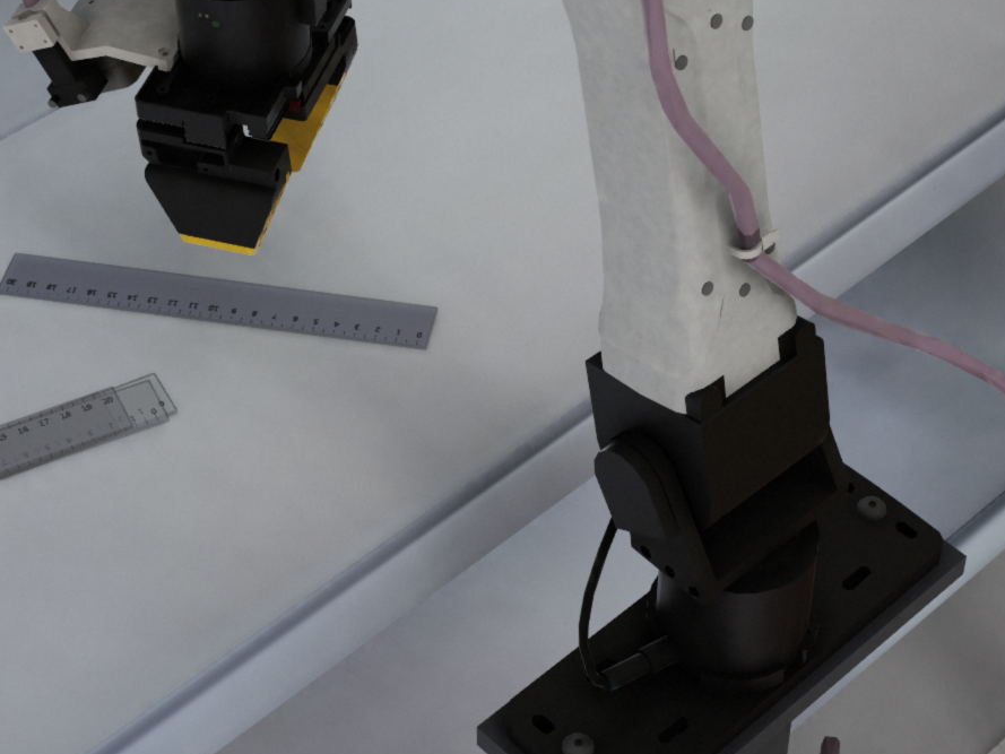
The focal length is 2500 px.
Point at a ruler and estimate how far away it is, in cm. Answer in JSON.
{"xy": [124, 288], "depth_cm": 119.7}
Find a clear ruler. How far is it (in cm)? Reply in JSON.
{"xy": [42, 429], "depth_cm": 112.2}
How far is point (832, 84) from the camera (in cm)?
132.3
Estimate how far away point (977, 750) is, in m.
1.85
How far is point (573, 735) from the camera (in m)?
0.97
